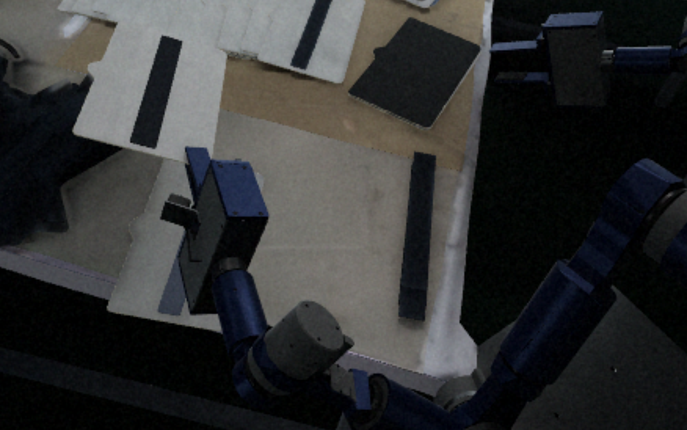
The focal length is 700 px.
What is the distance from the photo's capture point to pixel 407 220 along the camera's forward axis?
1.080 metres

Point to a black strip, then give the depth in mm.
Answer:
[421,200], 1100 mm

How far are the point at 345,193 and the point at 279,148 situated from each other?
0.138 m

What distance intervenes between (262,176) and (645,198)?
2.004ft

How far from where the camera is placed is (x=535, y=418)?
1380 millimetres

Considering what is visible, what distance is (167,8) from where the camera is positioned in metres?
1.301

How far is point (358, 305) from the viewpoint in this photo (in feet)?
3.221

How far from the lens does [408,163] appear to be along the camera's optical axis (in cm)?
116.4

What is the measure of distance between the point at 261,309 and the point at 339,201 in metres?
0.431

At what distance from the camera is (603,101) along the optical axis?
3.777ft

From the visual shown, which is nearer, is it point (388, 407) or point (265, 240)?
point (388, 407)

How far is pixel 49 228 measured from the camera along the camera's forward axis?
3.219 ft

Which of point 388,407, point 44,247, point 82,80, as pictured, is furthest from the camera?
point 82,80

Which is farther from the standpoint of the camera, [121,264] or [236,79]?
[236,79]

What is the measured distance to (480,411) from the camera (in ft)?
2.513

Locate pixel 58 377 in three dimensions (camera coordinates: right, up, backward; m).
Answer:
(-0.588, -0.335, -1.456)

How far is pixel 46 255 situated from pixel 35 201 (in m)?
0.089

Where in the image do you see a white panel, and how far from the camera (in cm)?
(317, 29), 133.7 cm

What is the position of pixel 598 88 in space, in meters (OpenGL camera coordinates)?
(0.413, 0.205, -1.140)
